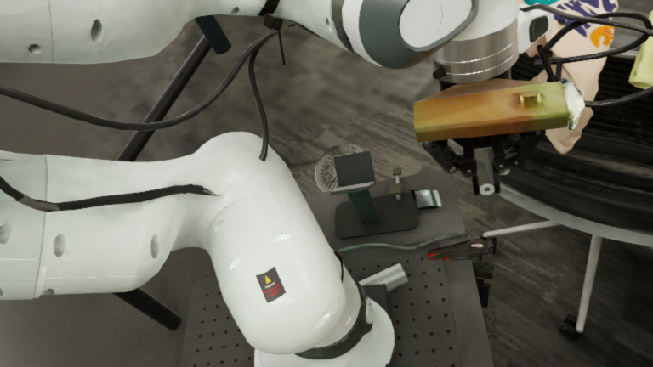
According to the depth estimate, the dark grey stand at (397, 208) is 91 centimeters from the camera.
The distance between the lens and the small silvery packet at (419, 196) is 91 centimeters.
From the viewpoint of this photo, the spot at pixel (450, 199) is 89 centimeters away.
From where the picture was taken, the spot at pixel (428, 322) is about 76 centimeters away.
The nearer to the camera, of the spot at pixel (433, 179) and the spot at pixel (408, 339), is the spot at pixel (408, 339).
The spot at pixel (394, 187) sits 90 centimeters from the camera.
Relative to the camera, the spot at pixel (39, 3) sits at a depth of 26 centimeters.
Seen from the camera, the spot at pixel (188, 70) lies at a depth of 87 centimeters.
